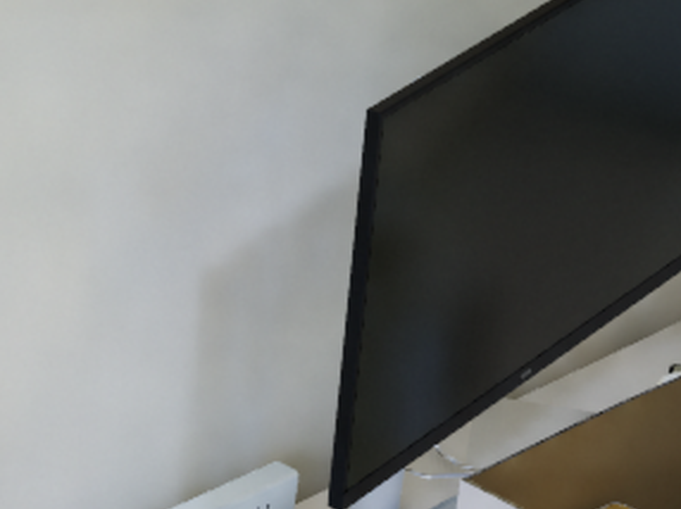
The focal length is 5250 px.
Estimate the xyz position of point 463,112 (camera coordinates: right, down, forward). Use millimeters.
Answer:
(101, -117, 4344)

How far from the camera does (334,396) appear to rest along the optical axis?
4.79m

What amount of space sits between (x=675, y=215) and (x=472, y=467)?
0.30 m

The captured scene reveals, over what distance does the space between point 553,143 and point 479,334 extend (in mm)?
176

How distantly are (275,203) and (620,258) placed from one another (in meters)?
0.33

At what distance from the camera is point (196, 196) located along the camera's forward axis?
4500 mm

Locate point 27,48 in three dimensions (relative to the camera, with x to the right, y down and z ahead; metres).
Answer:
(-0.253, -0.166, 4.239)

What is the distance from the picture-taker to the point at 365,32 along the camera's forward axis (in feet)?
15.09

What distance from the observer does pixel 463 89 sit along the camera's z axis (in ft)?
14.21

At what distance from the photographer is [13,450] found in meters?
4.44

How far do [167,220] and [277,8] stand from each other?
0.668ft

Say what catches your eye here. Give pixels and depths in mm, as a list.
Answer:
- monitor (491, 243): 4469 mm
- power strip (260, 507): 4648 mm

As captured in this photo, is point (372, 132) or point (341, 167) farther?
point (341, 167)

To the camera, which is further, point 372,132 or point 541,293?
point 541,293

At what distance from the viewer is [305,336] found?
4714mm

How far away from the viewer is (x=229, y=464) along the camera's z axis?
4.70 metres

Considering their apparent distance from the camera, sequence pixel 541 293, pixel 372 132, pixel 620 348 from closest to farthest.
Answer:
pixel 372 132 → pixel 541 293 → pixel 620 348

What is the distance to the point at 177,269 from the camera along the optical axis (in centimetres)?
452.0
